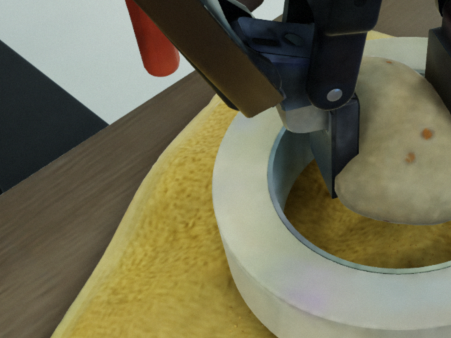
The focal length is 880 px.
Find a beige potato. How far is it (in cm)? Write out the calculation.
Location: (402, 146)
Endpoints: (400, 223), (431, 84)
Apparent span = √((431 - 400)² + (223 - 84)²) = 142 px
True span ≈ 4.0 cm
Distance from the camera = focal length × true span / apparent span = 880 × 4.0 / 142 = 24.8 cm
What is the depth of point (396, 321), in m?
0.218
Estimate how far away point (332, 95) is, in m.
0.210
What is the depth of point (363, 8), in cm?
19.0
